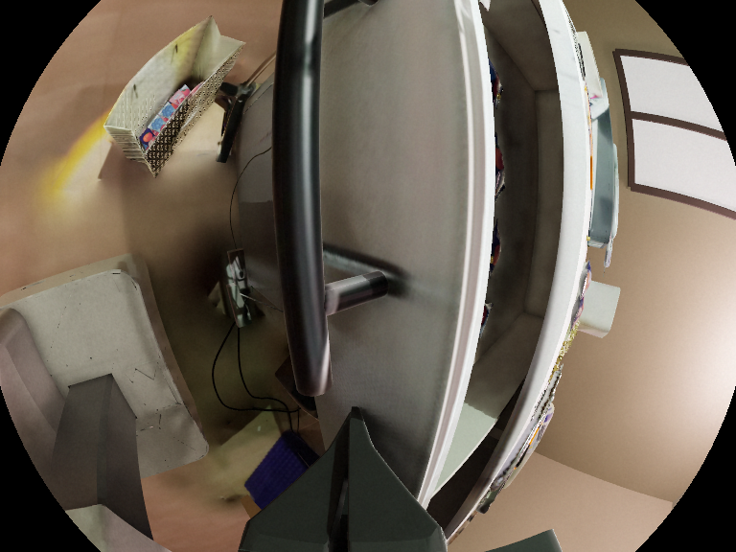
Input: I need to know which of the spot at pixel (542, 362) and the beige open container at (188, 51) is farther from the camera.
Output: Of the spot at pixel (542, 362) and the beige open container at (188, 51), the more distant from the viewpoint is the beige open container at (188, 51).
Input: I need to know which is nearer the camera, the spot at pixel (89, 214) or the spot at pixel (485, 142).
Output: Comparing the spot at pixel (89, 214) with the spot at pixel (485, 142), the nearer to the camera is the spot at pixel (485, 142).
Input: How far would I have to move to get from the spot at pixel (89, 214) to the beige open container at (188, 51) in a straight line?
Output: distance from the spot at pixel (89, 214) to the beige open container at (188, 51) is roughly 44.4 cm
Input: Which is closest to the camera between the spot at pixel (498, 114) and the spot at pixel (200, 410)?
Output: Out of the spot at pixel (498, 114) and the spot at pixel (200, 410), closest to the camera is the spot at pixel (498, 114).
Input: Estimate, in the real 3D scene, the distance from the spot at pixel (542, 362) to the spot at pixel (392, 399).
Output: Between the spot at pixel (542, 362) and the spot at pixel (392, 399), the distance is 15.0 cm.
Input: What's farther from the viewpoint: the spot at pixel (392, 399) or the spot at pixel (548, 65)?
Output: Between the spot at pixel (392, 399) and the spot at pixel (548, 65), the one lying at greater depth is the spot at pixel (548, 65).
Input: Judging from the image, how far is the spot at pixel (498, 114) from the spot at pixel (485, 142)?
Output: Straight-line distance, the spot at pixel (498, 114) to the spot at pixel (485, 142): 23.3 cm.
